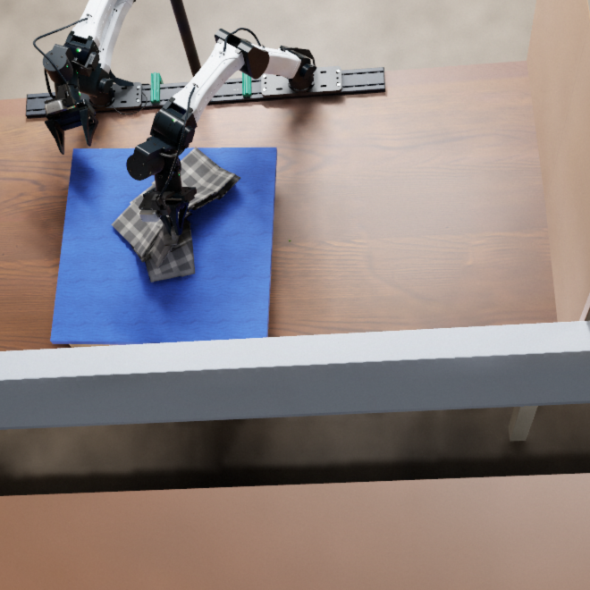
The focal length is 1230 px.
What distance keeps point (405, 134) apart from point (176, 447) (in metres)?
1.161

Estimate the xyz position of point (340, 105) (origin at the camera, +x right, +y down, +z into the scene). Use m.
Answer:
(0.112, -0.473, 3.059)

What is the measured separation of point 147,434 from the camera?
356.7 centimetres

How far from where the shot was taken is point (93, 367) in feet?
8.108

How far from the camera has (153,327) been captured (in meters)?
2.775

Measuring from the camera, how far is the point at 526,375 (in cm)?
238.9

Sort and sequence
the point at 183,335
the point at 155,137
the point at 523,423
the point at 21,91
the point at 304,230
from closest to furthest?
the point at 155,137 → the point at 183,335 → the point at 304,230 → the point at 523,423 → the point at 21,91

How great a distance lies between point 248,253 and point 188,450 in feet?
3.031

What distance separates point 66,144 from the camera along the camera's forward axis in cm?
308.8

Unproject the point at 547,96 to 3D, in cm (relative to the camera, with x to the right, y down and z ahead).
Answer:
(56.2, -44.1, 275.4)

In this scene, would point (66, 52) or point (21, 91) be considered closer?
point (66, 52)

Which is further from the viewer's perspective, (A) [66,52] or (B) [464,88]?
(B) [464,88]

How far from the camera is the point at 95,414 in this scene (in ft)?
7.993

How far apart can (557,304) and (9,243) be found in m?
1.319

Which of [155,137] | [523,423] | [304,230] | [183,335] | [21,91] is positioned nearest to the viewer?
[155,137]

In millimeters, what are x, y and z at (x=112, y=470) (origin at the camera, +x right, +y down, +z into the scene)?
(-527, 506, 3537)

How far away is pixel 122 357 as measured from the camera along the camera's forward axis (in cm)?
247.4

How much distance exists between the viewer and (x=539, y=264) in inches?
112.80

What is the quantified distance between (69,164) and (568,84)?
126.6cm

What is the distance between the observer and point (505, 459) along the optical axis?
345.3 centimetres

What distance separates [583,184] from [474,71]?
792 millimetres

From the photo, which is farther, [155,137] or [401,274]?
[401,274]

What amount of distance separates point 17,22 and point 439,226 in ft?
6.259
